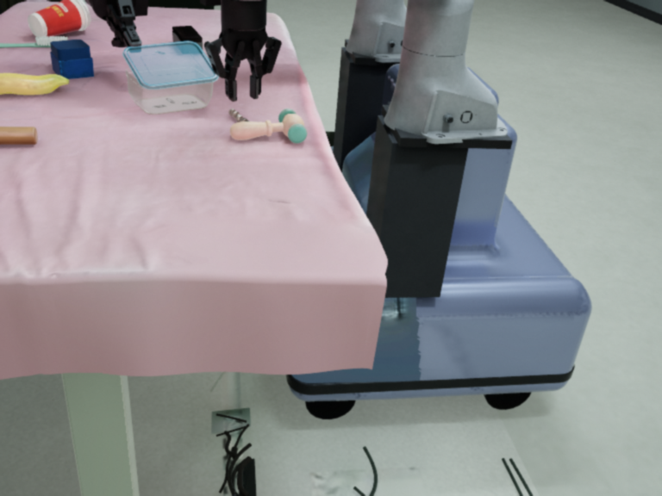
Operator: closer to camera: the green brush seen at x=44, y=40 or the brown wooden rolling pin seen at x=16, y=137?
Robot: brown wooden rolling pin
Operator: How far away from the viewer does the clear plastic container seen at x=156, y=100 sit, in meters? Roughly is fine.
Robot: 1.2
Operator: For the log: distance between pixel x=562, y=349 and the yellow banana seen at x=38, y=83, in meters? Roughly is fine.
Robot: 1.2
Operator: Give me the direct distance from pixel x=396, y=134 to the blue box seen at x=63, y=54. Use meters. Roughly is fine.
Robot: 0.7
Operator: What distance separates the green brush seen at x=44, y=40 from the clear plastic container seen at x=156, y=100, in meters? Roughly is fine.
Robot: 0.5
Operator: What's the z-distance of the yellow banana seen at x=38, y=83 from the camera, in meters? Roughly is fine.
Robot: 1.3
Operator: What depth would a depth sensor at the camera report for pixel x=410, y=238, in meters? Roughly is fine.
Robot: 1.3
